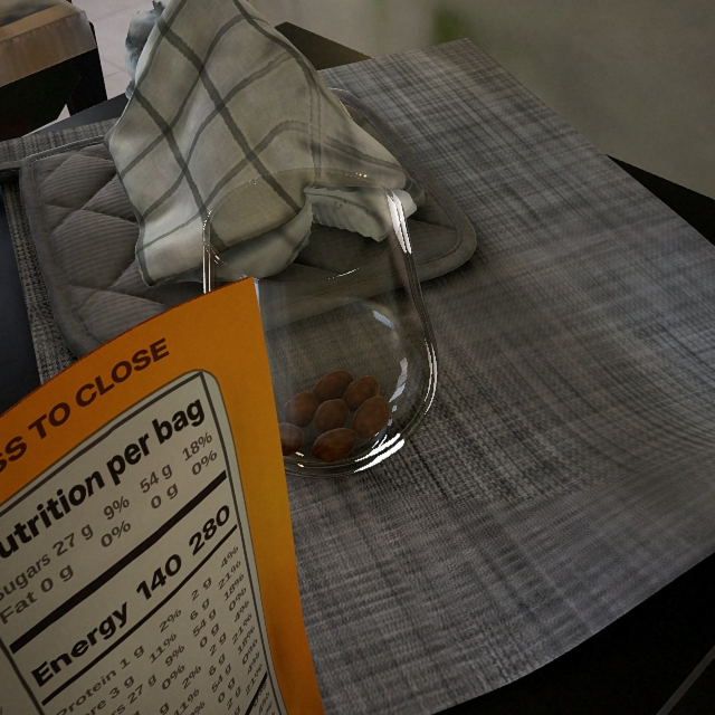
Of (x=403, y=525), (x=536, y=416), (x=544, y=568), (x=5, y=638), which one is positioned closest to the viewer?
(x=5, y=638)

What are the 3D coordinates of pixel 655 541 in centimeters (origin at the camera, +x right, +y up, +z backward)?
(10.3, -6.4, -32.8)

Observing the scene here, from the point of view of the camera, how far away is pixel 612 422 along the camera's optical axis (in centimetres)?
39.0

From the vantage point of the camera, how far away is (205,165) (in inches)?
18.07

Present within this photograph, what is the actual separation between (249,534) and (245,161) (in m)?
0.270

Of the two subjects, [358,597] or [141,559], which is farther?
[358,597]

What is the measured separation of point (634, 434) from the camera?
38.2 cm

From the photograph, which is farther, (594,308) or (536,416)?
(594,308)

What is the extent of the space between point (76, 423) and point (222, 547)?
0.159ft

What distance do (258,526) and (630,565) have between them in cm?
16.3

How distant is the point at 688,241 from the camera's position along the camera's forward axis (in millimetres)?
478

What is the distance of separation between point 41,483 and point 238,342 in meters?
0.048

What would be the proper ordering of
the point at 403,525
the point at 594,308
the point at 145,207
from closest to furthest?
1. the point at 403,525
2. the point at 594,308
3. the point at 145,207

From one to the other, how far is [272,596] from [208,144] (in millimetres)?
283

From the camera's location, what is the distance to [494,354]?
1.408 feet

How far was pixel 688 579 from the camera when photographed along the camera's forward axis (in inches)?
13.40

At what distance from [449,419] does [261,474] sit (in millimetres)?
199

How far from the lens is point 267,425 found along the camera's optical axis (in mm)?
208

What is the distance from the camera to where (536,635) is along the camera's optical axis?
32.2cm

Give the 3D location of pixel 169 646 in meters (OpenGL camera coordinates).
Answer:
(-0.039, -0.060, -0.198)

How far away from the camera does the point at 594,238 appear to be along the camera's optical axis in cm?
48.7

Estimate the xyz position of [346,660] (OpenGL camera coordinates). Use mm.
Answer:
(-4, -104, -323)

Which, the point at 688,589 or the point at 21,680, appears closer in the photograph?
the point at 21,680
